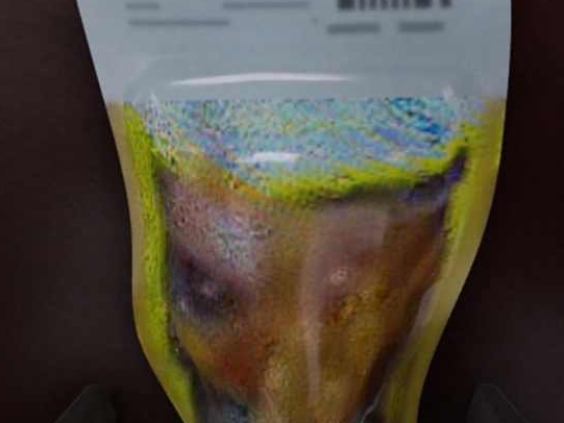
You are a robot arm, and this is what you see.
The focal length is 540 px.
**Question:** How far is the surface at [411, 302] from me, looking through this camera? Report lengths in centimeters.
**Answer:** Depth: 11.1 cm.

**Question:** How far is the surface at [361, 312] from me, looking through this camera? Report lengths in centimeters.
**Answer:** Depth: 10.3 cm.

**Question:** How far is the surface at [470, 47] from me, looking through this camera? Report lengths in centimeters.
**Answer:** Depth: 9.8 cm.

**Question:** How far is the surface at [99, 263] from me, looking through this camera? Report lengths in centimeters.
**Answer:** Depth: 11.8 cm.

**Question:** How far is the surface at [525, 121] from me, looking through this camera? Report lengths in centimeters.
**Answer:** Depth: 11.1 cm.

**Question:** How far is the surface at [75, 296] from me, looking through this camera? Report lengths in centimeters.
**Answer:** Depth: 12.0 cm.

